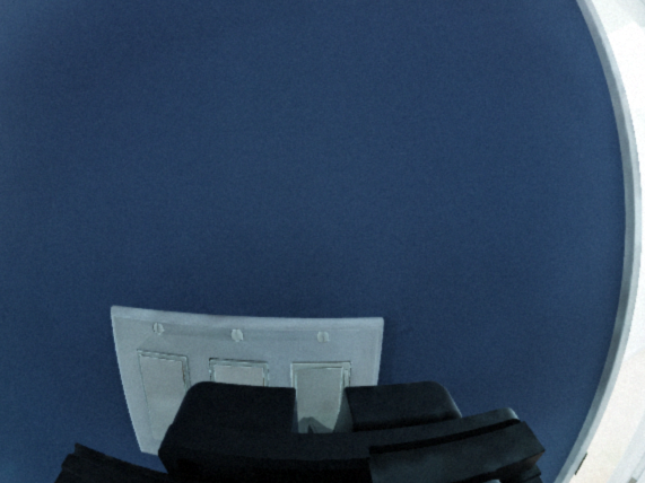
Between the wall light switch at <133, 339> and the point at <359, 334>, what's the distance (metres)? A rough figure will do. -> 0.13 m
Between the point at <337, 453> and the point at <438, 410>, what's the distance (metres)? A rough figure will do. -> 0.02 m
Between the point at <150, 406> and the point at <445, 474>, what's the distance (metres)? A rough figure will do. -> 0.18 m
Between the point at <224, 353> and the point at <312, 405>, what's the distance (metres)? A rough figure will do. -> 0.06 m
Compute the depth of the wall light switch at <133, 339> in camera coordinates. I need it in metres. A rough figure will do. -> 0.14 m
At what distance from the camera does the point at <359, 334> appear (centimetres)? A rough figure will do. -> 15 cm
